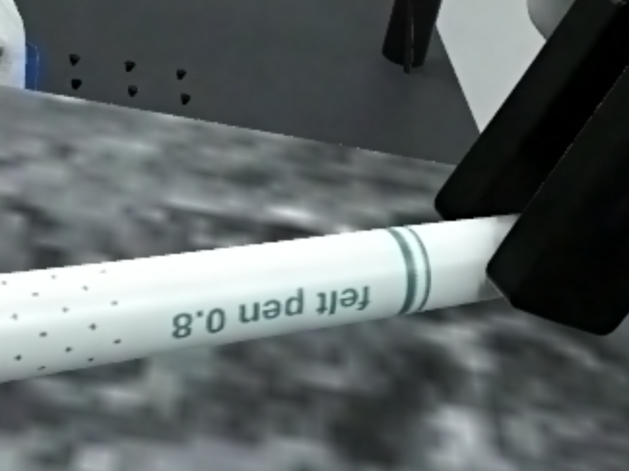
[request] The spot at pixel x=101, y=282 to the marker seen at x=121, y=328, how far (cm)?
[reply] around 0.6 centimeters
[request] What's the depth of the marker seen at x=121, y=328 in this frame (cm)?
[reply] around 17.4 centimeters
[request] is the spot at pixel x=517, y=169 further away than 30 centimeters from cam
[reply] no
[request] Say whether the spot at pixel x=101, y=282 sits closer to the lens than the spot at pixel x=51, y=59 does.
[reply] yes
